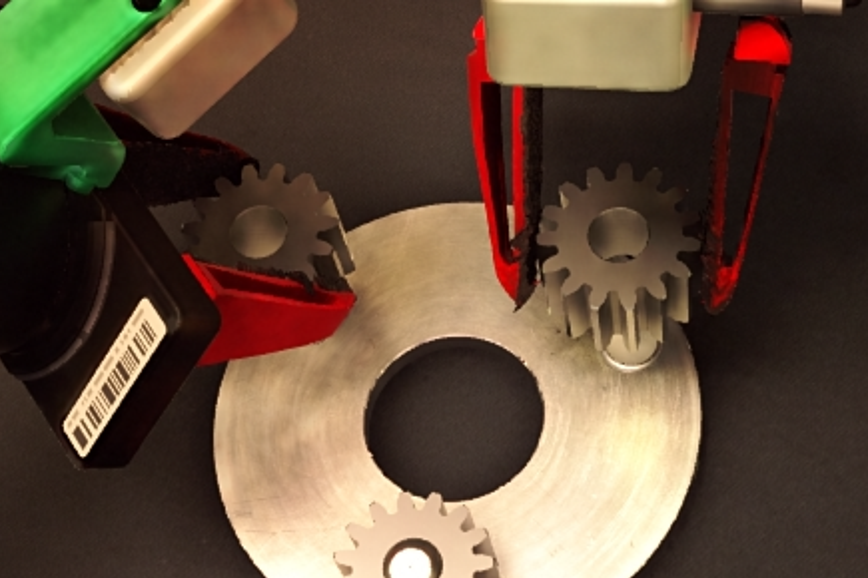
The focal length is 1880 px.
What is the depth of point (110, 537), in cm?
53.5
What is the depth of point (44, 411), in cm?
43.3
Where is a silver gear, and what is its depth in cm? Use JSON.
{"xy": [613, 224], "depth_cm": 48.1}
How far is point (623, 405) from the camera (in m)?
0.519
